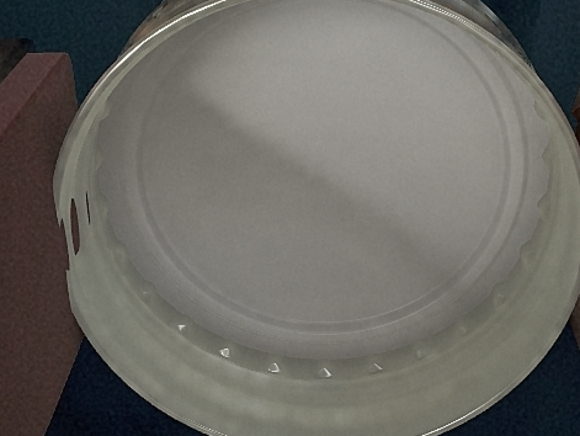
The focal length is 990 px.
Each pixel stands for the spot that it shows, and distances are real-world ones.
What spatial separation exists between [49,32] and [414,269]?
0.164 ft

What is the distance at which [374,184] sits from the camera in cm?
8.2

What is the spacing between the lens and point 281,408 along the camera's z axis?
0.083 metres

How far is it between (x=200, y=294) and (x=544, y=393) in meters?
0.047

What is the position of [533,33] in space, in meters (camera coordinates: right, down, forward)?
(0.042, -0.032, 0.167)

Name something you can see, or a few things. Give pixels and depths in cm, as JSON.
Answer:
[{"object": "small whitish round container", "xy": [390, 234], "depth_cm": 8.4}]

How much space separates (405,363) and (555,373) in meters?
0.034

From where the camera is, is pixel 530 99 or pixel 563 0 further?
pixel 563 0

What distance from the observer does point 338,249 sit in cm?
8.5

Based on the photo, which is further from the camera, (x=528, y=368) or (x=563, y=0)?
(x=563, y=0)

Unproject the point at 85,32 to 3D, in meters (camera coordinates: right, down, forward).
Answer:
(-0.025, -0.023, 0.124)

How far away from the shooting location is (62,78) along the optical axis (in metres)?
0.072

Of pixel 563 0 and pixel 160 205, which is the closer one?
pixel 160 205

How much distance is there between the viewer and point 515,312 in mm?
81

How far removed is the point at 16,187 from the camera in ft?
0.203

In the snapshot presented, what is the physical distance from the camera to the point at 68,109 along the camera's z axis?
73 mm

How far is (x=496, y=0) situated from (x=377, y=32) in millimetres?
106

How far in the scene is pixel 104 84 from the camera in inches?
2.58
